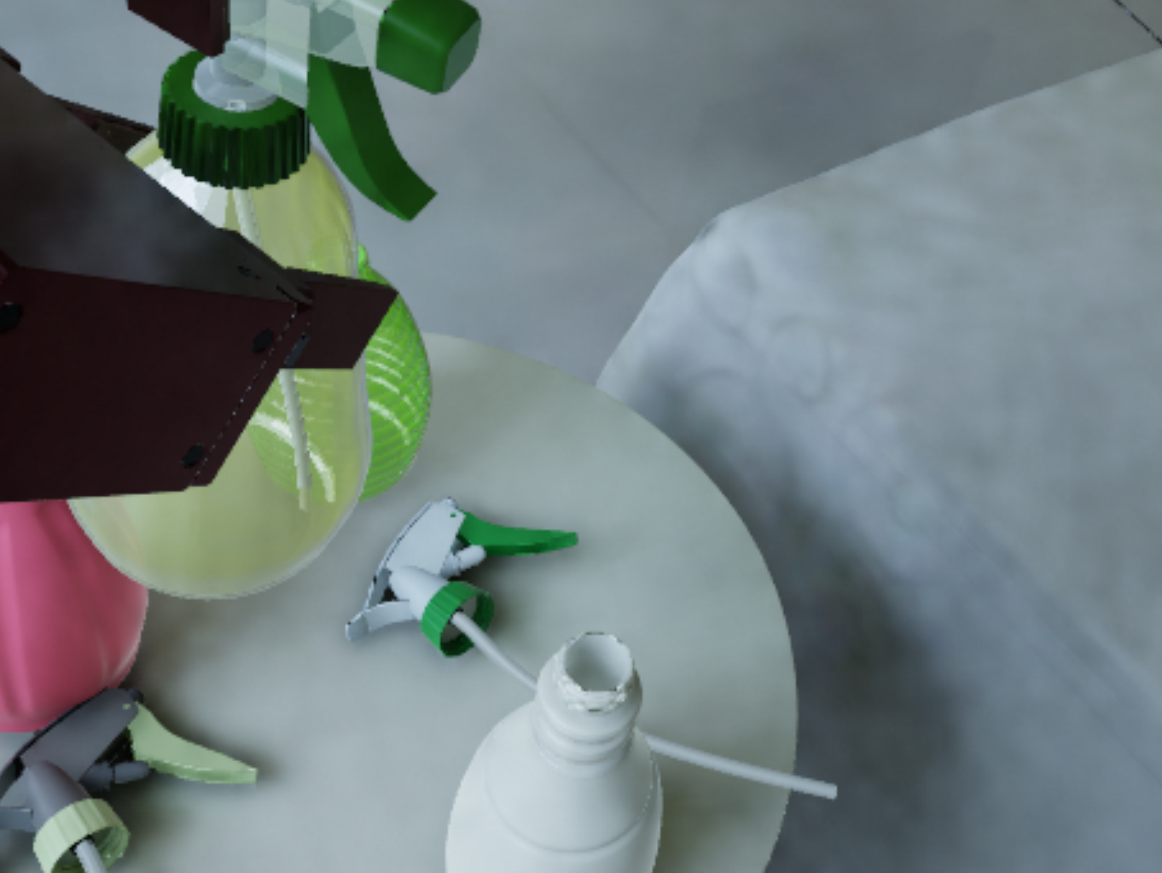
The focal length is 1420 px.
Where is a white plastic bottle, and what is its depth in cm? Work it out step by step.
Location: (528, 812)
Opposite edges: (468, 768), (659, 831)
Span in pixels = √((659 − 468)² + (831 − 768)²) = 201 px
Physical span ≈ 7.3 cm
Distance = focal length × physical span ÷ span in pixels = 1420 × 7.3 ÷ 201 = 51.6 cm
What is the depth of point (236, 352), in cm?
25.7
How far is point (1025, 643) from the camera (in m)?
0.74
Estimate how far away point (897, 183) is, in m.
0.95
